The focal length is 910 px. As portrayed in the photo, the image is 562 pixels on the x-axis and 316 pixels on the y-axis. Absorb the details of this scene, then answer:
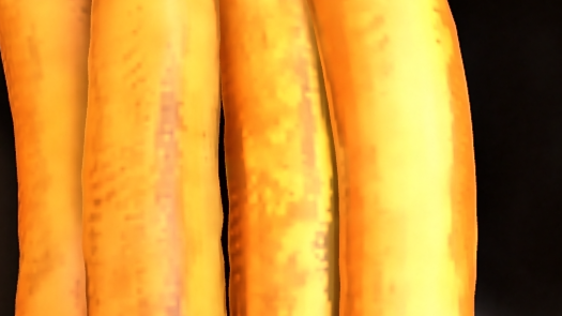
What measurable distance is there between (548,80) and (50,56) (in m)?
0.13

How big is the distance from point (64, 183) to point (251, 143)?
0.155 feet

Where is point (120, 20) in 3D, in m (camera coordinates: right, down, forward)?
(-0.039, -0.033, 0.224)

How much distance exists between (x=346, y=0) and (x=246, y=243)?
6.6 centimetres

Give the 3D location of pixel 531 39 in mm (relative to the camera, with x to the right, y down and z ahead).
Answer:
(68, -32, 241)

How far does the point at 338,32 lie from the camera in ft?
0.74

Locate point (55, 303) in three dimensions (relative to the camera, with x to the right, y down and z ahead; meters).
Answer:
(-0.055, 0.036, 0.228)

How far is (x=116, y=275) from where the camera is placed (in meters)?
0.22

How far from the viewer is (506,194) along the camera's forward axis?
0.784 feet

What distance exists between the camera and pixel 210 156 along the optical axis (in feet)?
0.77

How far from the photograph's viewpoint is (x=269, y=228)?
23.1 centimetres

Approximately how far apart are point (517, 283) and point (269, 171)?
72 millimetres

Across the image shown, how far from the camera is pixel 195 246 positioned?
0.23 m

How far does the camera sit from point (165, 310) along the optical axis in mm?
220

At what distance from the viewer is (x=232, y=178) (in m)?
0.24

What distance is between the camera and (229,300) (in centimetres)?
24.1

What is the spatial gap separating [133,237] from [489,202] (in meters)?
0.09

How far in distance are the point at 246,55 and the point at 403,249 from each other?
6.4 centimetres
